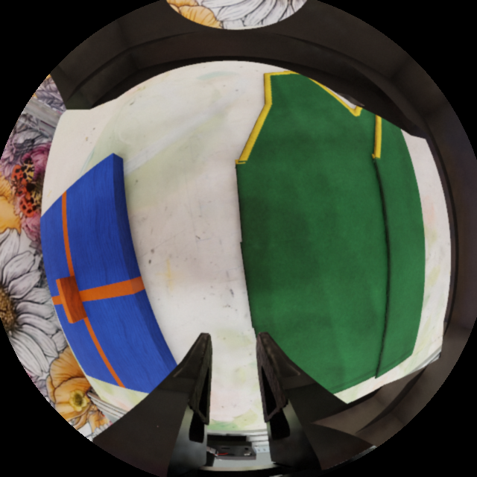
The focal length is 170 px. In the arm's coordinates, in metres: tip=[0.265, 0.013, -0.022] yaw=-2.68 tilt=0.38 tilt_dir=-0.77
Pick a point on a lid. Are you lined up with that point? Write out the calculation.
Lid: at (88, 253)
Where the gripper would land: (241, 300)
Offset right in the picture: about -0.173 m
Offset up in the picture: about 0.038 m
Picture right, in the arm's axes = (cos(yaw), sin(yaw)) = (cos(-2.68), sin(-2.68)) = (-0.895, -0.445)
Picture up, in the arm's axes = (-sin(yaw), cos(yaw)) = (0.445, -0.895)
Move = offset right * picture right + offset up * picture up = -0.173 * (-0.895, -0.445) + 0.038 * (0.445, -0.895) = (0.172, 0.043) m
Target = tip + move = (0.265, 0.013) + (0.172, 0.043) = (0.437, 0.056) m
Distance to move = sqrt(0.172^2 + 0.043^2) = 0.177 m
Lined up (within 0.02 m)? 0.177 >= 0.02, so no
